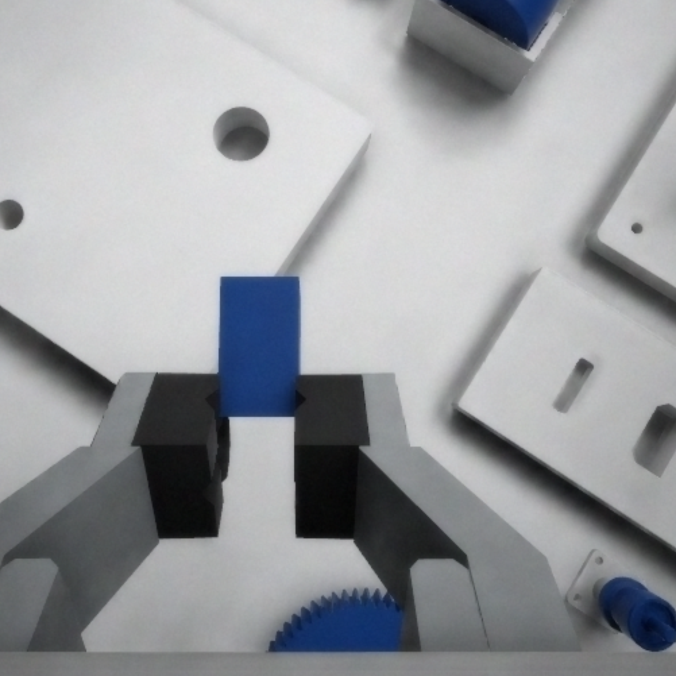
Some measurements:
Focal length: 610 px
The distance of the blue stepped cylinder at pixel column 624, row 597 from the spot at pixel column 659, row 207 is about 0.11 m.
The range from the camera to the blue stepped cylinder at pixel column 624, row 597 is 0.16 m.
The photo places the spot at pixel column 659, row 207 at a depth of 0.19 m.
